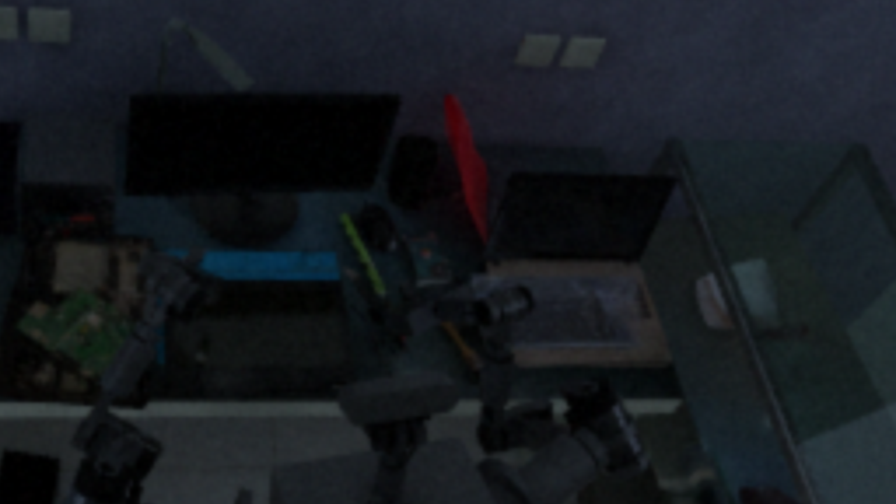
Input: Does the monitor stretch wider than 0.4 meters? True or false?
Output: True.
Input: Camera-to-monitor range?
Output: 2.28 meters.
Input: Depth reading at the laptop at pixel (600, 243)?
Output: 2.45 meters.
